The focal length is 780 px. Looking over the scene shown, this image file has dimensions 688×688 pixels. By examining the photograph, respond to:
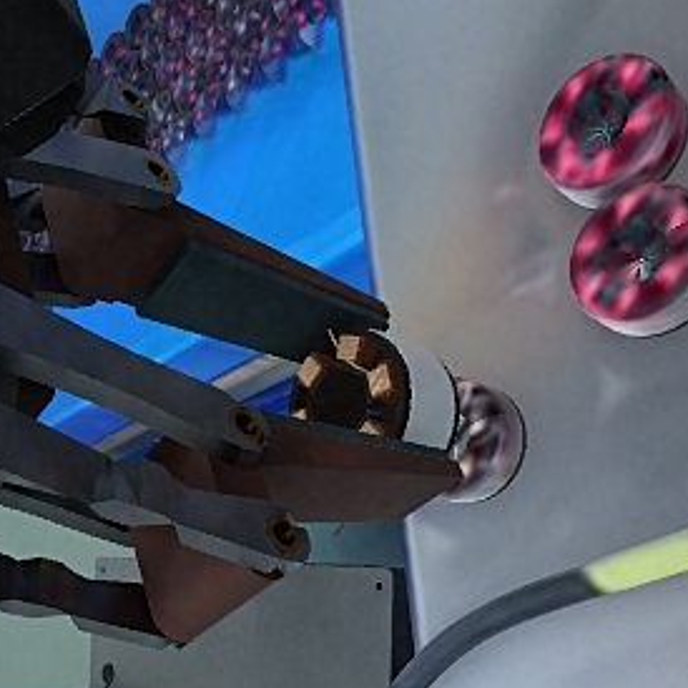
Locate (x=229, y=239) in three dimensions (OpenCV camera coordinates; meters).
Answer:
(-0.022, -0.018, 0.158)

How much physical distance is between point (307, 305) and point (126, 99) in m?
0.05

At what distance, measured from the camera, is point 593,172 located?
0.693ft

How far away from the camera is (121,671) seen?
3.355ft

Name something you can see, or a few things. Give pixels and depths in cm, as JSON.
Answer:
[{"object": "pink stator", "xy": [616, 134], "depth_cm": 21.7}]

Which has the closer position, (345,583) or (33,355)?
(33,355)

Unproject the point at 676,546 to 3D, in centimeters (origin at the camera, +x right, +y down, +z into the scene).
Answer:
(7.9, 4.9, 17.8)

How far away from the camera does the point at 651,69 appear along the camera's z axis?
0.21 meters

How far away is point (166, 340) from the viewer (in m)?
0.45

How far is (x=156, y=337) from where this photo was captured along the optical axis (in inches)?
17.83

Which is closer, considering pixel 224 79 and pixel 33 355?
pixel 33 355

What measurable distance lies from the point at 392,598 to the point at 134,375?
70.0 centimetres

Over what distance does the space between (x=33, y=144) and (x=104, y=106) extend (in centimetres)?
5.9

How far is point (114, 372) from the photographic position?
0.337 ft

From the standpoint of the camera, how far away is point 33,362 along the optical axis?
0.314 ft

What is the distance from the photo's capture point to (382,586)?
0.76 m

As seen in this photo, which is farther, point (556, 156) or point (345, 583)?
point (345, 583)

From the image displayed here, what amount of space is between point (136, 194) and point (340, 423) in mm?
72
